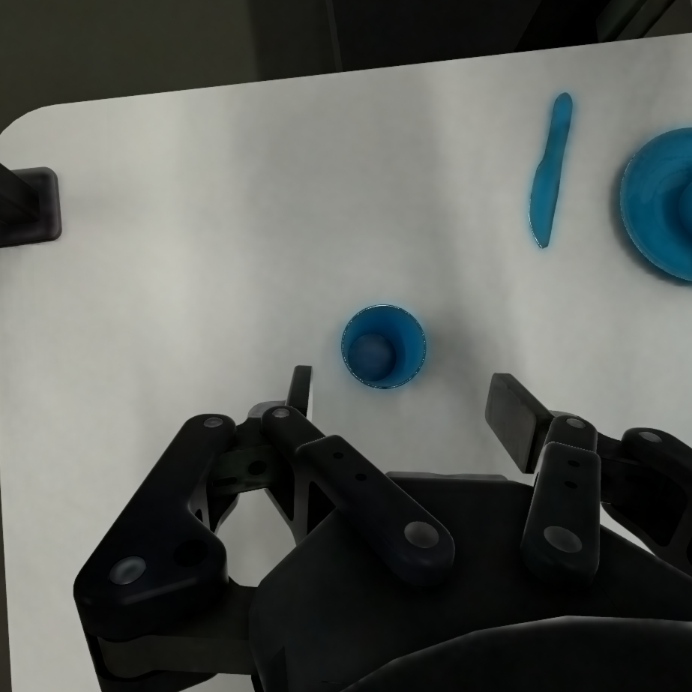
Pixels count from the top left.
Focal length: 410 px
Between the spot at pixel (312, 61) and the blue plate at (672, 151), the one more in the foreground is the blue plate at (672, 151).
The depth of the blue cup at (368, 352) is 24.5 cm.
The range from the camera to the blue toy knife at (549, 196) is 26.4 cm.
